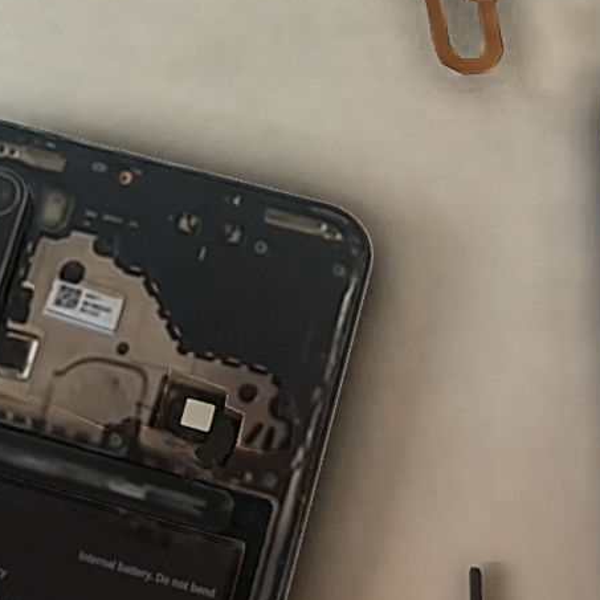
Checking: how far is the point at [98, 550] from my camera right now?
The point at [98, 550] sits about 12.7 cm away.
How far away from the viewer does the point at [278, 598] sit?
12.6 cm, roughly.
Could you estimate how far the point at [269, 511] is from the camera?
Estimated at 13.2 cm.
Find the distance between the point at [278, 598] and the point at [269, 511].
It comes to 1.3 cm.
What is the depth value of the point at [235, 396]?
Estimated at 13.0 cm.
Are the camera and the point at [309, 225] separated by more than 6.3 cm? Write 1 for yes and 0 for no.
1
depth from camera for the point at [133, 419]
Depth: 12.9 cm.
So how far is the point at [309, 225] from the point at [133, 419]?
I get 4.2 cm.
